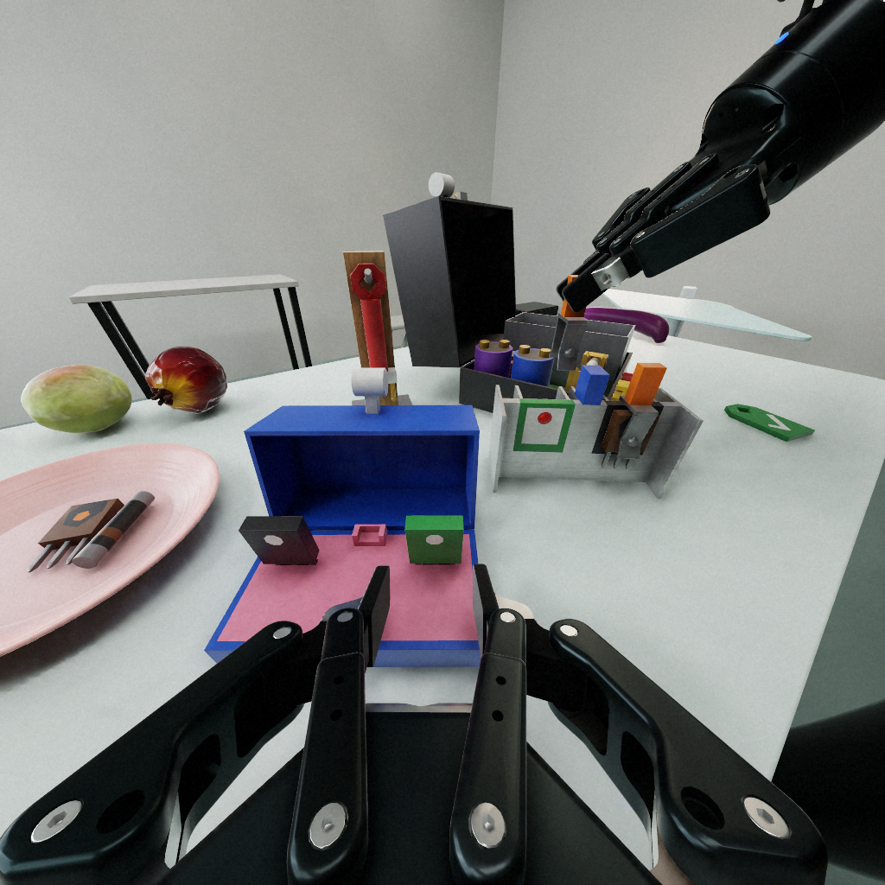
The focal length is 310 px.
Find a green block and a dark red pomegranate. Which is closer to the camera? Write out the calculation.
Green block: pixel (440, 549), depth ≈ 16.7 cm
Dark red pomegranate: pixel (175, 385), depth ≈ 33.8 cm
Depths: 16.7 < 33.8
Closer: green block
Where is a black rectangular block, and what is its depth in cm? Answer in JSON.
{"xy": [269, 533], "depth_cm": 15.7}
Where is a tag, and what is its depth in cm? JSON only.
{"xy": [797, 431], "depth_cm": 33.3}
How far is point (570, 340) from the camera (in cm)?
25.1
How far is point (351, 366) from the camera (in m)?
0.523
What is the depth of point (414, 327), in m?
0.383
